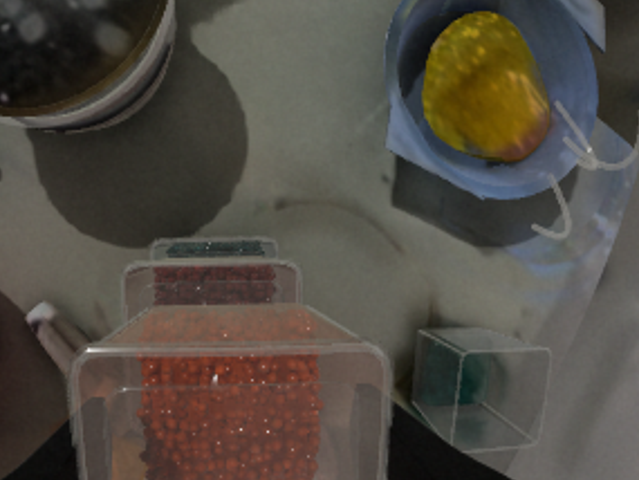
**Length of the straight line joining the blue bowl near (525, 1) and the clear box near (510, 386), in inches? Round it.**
8

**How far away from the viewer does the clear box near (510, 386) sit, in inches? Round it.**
11

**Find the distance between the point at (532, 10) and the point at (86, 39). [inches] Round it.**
9

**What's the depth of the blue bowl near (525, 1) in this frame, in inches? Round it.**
11

